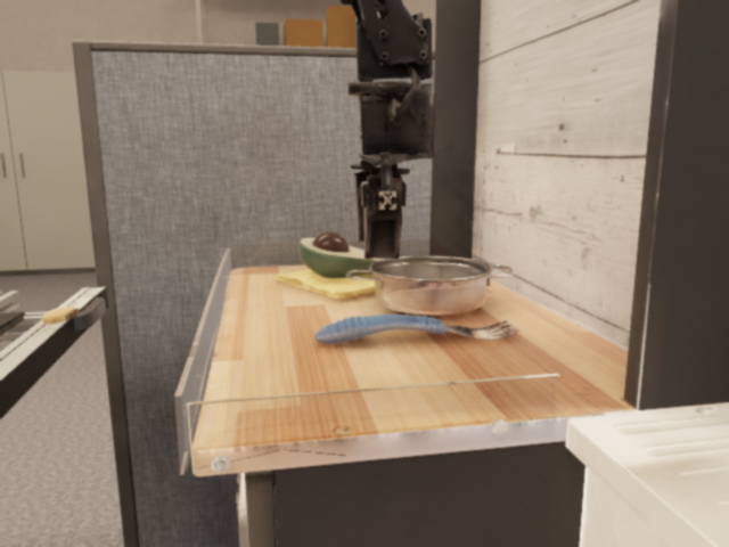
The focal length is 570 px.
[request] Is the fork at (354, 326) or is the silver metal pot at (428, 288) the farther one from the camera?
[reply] the silver metal pot
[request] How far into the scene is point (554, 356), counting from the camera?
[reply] 342 millimetres
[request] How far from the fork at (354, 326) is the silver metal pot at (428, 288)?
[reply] 83 millimetres
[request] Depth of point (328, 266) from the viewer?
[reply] 510 millimetres
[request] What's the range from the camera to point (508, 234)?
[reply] 511 millimetres
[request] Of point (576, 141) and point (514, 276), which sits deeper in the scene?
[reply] point (514, 276)
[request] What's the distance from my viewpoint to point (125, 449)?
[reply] 671 millimetres
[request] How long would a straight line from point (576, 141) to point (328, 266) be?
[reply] 229 millimetres
